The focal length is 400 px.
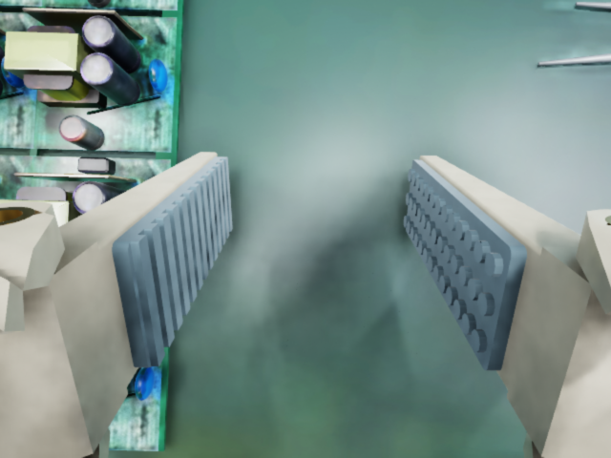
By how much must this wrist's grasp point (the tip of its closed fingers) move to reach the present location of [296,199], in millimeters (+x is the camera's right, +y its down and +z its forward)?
(-6, 1, 6)

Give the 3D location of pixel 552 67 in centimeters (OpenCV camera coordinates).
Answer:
(6.9, -4.5, 11.0)

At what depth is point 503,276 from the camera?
50 mm

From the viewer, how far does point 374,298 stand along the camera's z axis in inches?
4.25

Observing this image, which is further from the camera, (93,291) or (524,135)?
(524,135)

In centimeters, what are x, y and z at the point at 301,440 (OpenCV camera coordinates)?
(-0.1, 5.6, 10.7)

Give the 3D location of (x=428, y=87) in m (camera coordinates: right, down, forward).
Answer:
(0.034, -0.039, 0.110)

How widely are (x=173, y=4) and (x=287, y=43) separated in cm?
3.2

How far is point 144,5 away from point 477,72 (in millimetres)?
93

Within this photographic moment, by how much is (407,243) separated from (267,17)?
0.243 feet

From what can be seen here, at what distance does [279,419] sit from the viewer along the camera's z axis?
4.21 inches

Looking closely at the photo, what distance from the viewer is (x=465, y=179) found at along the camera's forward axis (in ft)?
0.249

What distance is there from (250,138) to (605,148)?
0.323ft

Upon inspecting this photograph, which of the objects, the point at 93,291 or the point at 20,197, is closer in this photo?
the point at 93,291

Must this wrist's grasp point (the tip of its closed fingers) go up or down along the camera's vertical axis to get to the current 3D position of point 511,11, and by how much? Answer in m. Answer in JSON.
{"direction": "up", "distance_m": 0.052}

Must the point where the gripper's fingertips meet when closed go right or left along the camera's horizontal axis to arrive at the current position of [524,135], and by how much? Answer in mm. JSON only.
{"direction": "right", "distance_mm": 57}

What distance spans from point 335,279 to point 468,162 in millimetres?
49

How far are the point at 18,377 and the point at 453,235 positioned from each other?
6.2cm

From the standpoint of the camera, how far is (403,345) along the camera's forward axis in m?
0.107

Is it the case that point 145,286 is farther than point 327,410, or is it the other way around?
point 327,410

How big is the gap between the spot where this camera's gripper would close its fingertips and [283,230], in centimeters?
1.5

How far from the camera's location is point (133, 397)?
106mm

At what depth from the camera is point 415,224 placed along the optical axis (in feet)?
0.310

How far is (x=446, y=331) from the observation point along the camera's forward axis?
0.351 ft

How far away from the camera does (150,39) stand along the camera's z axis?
4.33 inches
